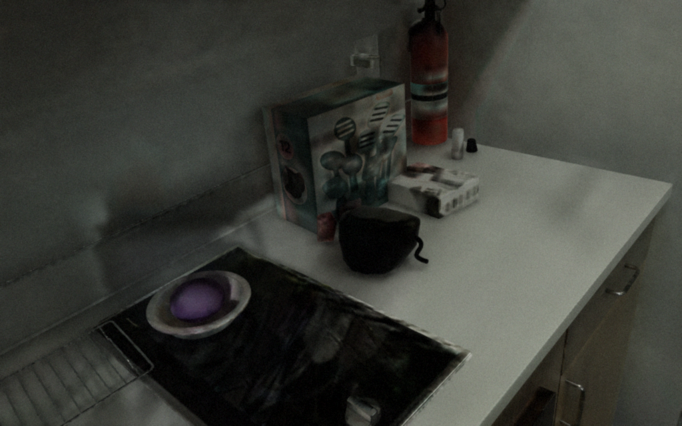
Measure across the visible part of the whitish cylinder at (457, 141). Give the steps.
Physical size ≈ 7.7 cm
Edge pixels: (457, 128), (457, 160)
Size in pixels = 160 - 128 = 32 px
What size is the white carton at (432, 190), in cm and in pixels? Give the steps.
Physical size ≈ 18.2 cm
Edge pixels: (388, 181), (475, 200)
Size in pixels = √((475 - 388)² + (200 - 181)²) = 89 px
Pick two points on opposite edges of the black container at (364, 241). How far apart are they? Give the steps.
Physical size ≈ 13.7 cm
Edge pixels: (339, 243), (419, 226)
Size in pixels = √((419 - 339)² + (243 - 226)²) = 82 px
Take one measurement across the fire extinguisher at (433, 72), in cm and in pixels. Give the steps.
Physical size ≈ 9.3 cm
Edge pixels: (410, 72), (448, 72)
Size in pixels = 448 - 410 = 38 px
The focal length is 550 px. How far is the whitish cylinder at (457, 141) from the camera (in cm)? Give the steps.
Depth = focal length × physical size / size in pixels = 550 × 7.7 / 32 = 132.3 cm
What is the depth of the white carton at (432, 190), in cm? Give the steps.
Depth = focal length × physical size / size in pixels = 550 × 18.2 / 89 = 112.5 cm
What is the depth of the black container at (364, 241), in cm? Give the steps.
Depth = focal length × physical size / size in pixels = 550 × 13.7 / 82 = 91.9 cm
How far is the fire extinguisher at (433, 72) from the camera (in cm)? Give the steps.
Depth = focal length × physical size / size in pixels = 550 × 9.3 / 38 = 134.6 cm
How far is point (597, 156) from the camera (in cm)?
128.0
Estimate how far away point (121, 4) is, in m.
0.853
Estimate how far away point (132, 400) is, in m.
0.734
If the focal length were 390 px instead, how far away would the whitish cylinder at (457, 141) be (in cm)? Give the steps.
Depth = focal length × physical size / size in pixels = 390 × 7.7 / 32 = 93.8 cm
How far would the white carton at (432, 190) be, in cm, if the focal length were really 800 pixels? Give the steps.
Depth = focal length × physical size / size in pixels = 800 × 18.2 / 89 = 163.6 cm
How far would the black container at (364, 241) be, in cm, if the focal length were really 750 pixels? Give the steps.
Depth = focal length × physical size / size in pixels = 750 × 13.7 / 82 = 125.3 cm
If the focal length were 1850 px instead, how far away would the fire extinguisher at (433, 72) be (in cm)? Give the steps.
Depth = focal length × physical size / size in pixels = 1850 × 9.3 / 38 = 452.8 cm
